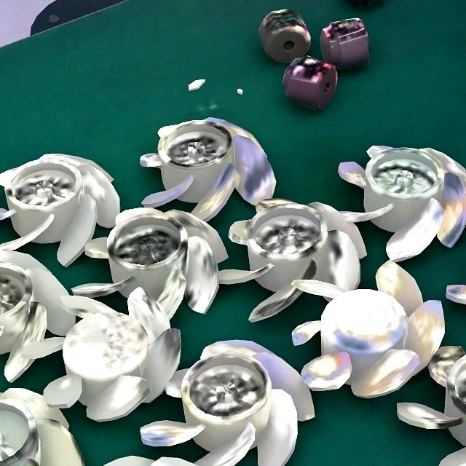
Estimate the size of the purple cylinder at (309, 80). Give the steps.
Physical size ≈ 1.9 cm
Endpoints: (301, 106), (317, 59)
Apparent size = sqrt((317 - 301)^2 + (106 - 59)^2) = 50 px
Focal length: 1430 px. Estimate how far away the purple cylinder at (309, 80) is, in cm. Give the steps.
Distance from the camera = focal length * physical size / apparent size = 1430 * 1.9 / 50 = 54.3 cm
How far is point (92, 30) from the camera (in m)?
0.605
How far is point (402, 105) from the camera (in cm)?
55.7
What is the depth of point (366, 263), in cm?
49.7
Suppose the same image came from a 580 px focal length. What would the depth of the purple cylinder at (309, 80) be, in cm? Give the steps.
Distance from the camera = focal length * physical size / apparent size = 580 * 1.9 / 50 = 22.0 cm
